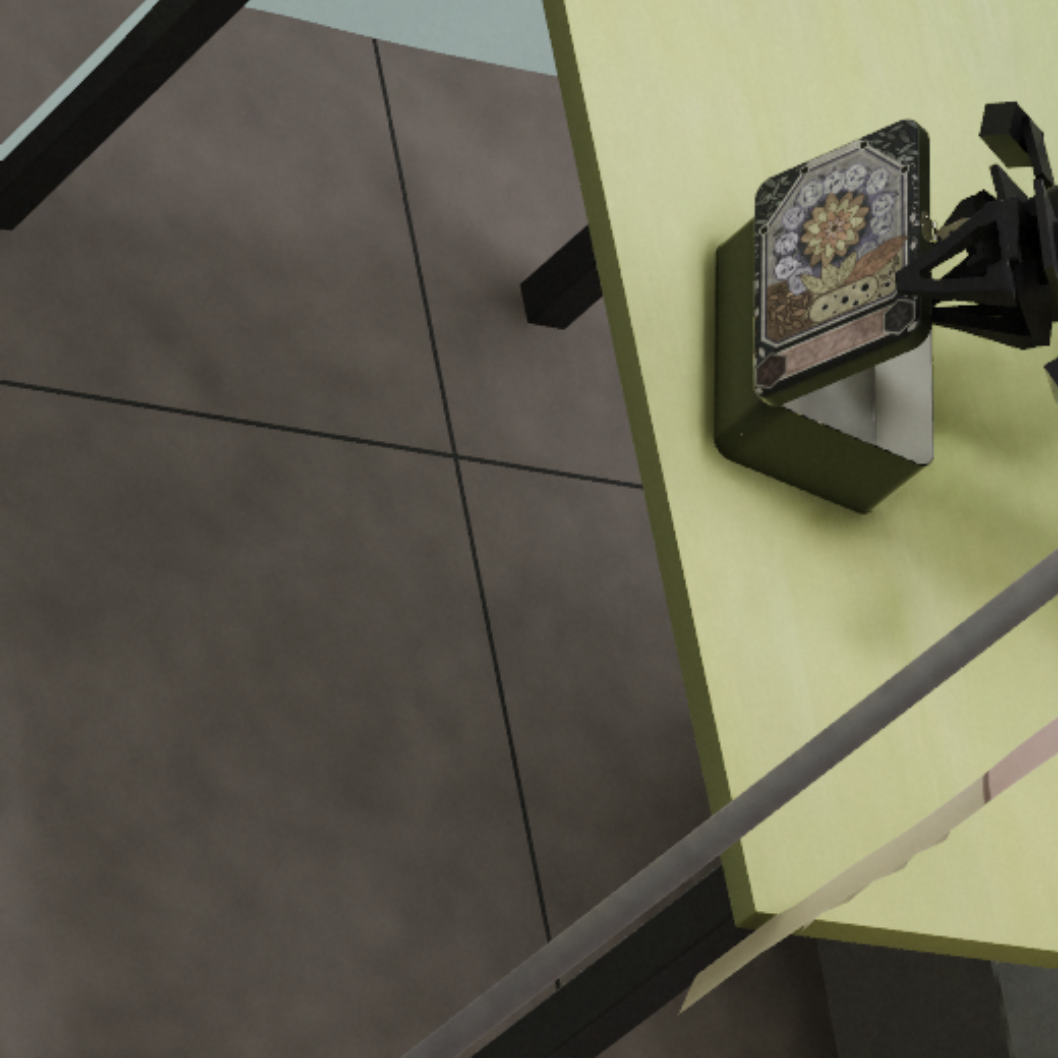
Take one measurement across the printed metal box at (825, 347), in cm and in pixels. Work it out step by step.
Physical size ≈ 22.2 cm
Edge pixels: (805, 489), (855, 140)
Apparent size = sqrt((855 - 805)^2 + (489 - 140)^2) = 353 px
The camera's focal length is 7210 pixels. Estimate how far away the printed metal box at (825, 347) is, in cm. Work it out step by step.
Distance from the camera = focal length * physical size / apparent size = 7210 * 22.2 / 353 = 453.4 cm
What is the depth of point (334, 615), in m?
5.283
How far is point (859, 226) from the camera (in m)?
4.494
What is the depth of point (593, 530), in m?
5.493
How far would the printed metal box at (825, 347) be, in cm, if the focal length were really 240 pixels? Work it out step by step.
Distance from the camera = focal length * physical size / apparent size = 240 * 22.2 / 353 = 15.1 cm
